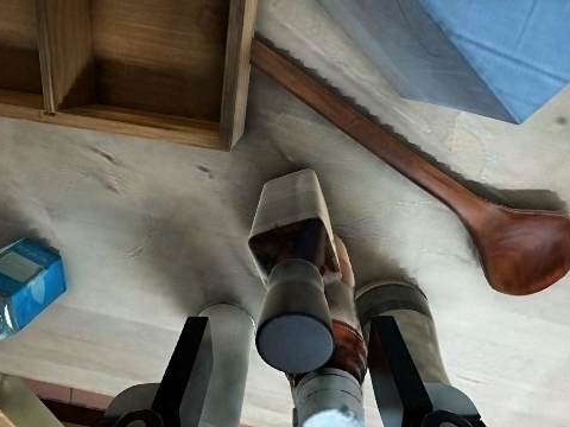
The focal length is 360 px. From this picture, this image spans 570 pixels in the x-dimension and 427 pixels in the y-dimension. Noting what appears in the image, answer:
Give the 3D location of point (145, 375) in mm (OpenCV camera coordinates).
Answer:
(-128, 149, 331)

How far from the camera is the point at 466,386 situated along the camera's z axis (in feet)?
1.064

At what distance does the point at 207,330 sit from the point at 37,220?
22.8 centimetres

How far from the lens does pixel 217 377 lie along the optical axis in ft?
0.745

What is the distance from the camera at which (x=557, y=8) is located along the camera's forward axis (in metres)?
0.098

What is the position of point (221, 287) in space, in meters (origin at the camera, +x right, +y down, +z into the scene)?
(-0.051, 0.060, 0.292)

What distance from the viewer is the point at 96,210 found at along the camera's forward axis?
27.0cm

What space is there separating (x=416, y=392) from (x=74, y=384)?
0.356m

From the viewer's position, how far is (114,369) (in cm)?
32.9

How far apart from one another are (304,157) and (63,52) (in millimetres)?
151

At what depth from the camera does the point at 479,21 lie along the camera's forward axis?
0.326 feet

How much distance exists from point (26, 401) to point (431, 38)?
67.9 cm

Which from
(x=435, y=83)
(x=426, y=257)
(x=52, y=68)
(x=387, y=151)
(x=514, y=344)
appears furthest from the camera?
(x=514, y=344)

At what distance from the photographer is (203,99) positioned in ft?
0.751

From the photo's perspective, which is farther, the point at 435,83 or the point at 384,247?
the point at 384,247

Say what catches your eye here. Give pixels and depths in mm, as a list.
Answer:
- brown wooden spoon [510,254]: 267 mm
- small blue jar [36,273]: 258 mm
- dark bottle [279,220]: 179 mm

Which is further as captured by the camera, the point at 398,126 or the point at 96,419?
the point at 96,419

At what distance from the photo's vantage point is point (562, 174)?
24.9 centimetres
